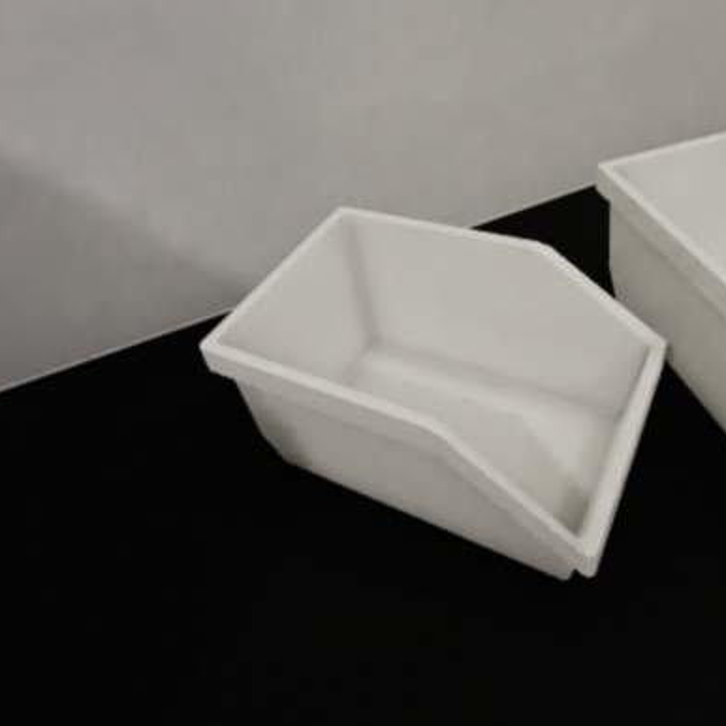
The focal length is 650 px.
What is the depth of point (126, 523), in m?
0.416
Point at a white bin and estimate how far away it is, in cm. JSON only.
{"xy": [442, 401], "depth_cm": 45.0}
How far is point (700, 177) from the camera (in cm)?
45.8
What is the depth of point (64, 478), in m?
0.454
